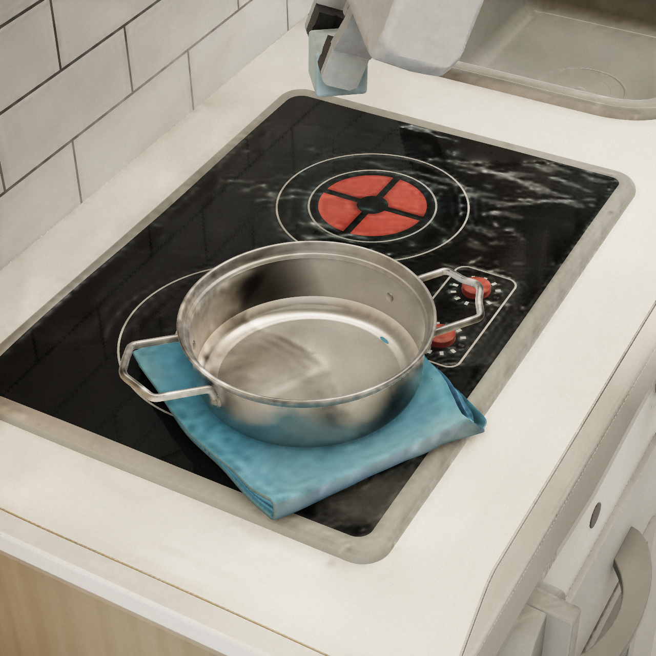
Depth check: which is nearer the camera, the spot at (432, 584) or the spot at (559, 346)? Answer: spot at (432, 584)
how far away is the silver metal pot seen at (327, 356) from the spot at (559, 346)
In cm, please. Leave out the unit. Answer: 10.0
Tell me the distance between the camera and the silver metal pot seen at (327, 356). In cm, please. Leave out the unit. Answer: 58.1
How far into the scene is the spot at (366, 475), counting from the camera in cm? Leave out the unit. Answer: 53.3
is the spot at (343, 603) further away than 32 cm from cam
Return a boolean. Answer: True
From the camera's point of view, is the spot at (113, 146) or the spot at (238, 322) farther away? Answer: spot at (113, 146)
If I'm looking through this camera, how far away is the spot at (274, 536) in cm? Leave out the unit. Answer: 52.4
